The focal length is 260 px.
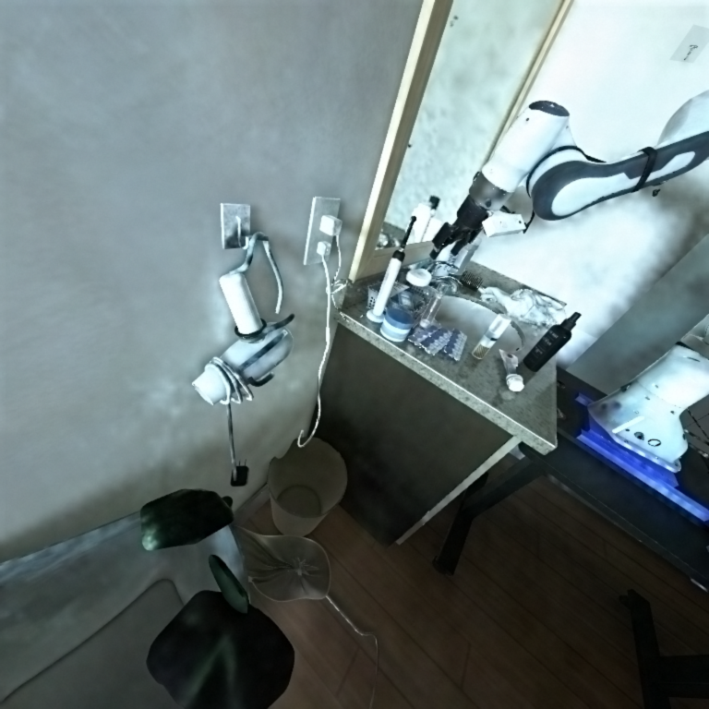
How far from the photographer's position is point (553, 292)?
3.676 ft

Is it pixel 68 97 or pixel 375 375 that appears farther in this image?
pixel 375 375

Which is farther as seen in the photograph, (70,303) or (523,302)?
(523,302)

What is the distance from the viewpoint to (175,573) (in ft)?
2.034

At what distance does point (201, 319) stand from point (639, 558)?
2.270 metres

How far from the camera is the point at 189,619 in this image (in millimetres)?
343

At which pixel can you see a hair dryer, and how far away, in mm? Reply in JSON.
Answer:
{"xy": [250, 365], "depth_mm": 418}

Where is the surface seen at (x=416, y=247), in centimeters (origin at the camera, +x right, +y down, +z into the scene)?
(20.9, -35.8, 86.8)

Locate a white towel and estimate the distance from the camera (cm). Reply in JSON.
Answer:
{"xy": [544, 306], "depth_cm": 105.6}

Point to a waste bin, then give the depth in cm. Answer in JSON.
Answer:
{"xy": [298, 475], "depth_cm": 113.3}

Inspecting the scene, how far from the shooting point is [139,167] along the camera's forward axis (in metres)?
0.241

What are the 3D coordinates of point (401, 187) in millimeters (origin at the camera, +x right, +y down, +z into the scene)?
(111, -396, 614)

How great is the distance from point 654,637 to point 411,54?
2.042 metres

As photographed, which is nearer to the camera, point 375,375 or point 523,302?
point 375,375

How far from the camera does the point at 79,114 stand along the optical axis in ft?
0.651

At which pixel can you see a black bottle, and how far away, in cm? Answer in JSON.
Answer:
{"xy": [551, 338], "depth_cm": 66.2}

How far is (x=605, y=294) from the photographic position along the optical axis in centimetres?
102.9

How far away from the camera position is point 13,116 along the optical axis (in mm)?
178

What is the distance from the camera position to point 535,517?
1.374 meters

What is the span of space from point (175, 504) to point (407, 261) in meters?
0.854

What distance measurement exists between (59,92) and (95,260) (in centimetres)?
12.4
